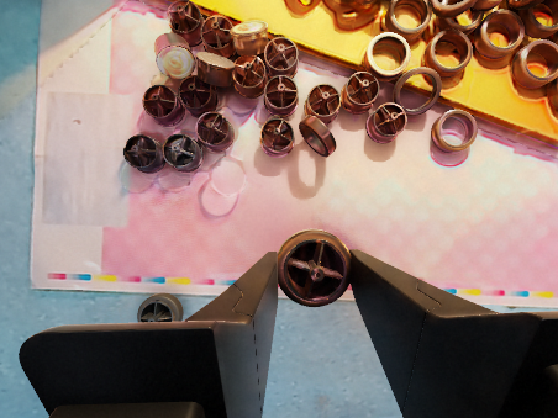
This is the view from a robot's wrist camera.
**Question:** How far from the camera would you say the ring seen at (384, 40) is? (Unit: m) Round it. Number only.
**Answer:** 0.19

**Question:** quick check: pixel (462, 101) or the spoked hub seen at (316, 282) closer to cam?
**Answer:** spoked hub seen at (316, 282)

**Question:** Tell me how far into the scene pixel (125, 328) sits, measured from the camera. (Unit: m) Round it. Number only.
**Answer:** 0.03

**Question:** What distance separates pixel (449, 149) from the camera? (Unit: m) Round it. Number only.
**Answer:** 0.19

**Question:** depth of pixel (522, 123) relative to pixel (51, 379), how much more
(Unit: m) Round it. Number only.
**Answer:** 0.16

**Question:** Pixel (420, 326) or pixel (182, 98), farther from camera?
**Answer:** pixel (182, 98)

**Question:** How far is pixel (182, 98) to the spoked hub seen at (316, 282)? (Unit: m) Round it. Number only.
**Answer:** 0.17

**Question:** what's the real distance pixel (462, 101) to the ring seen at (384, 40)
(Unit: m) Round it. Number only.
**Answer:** 0.08

